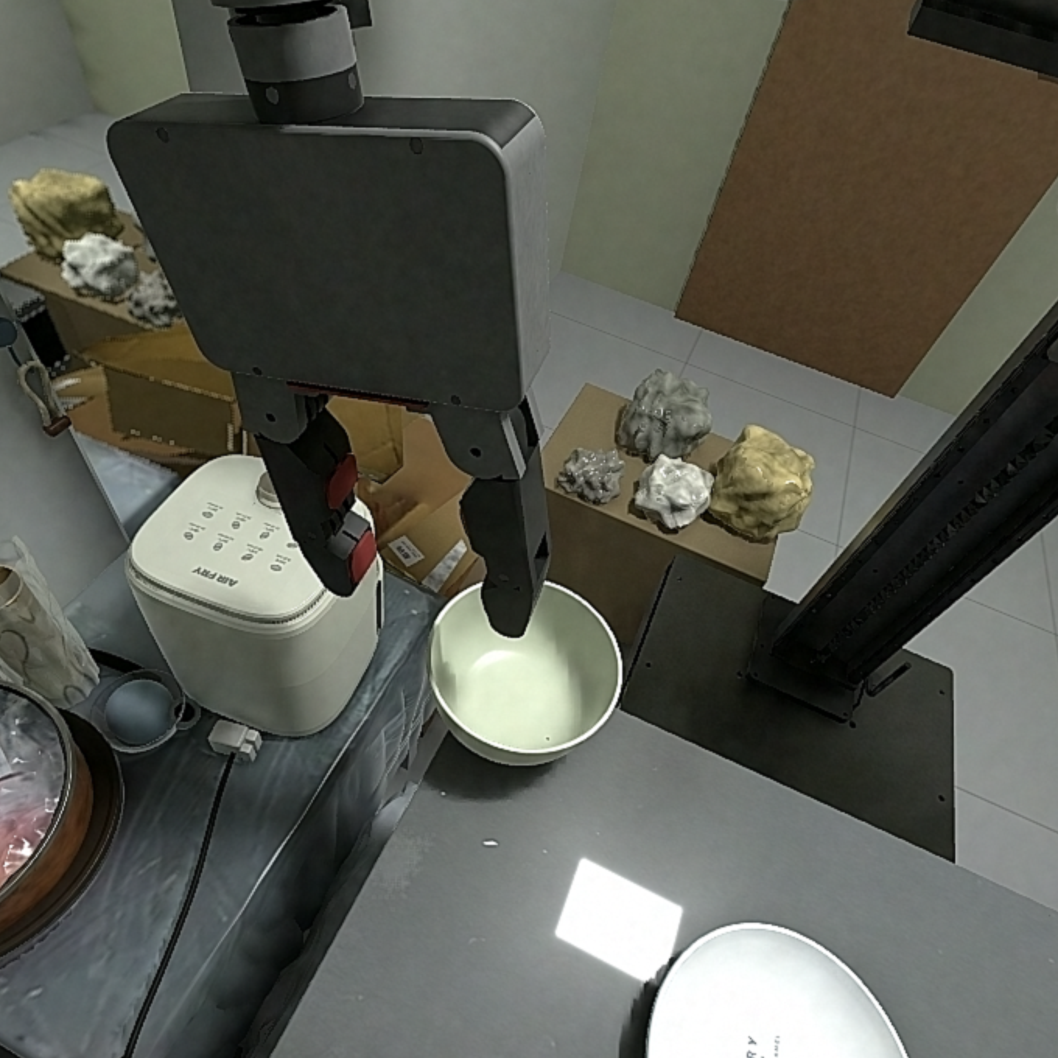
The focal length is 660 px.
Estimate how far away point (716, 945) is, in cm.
44.2
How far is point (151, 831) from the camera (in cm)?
67.5
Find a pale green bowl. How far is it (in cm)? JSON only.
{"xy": [579, 672], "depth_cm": 56.0}
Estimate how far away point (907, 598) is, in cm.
92.6
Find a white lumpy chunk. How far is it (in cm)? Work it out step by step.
Pixel: (679, 489)
Endpoints: (639, 477), (706, 507)
Size in the image = √((706 - 639)² + (507 - 477)²) = 73 px
True size ≈ 14.4 cm
Depth = focal length · true size / size in the image = 660 · 14.4 / 73 = 130.2 cm
